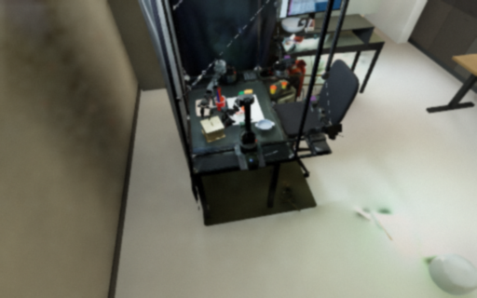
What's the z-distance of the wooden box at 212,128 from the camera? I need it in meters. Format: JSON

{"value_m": 1.94}

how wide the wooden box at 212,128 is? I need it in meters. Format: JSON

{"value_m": 0.16}

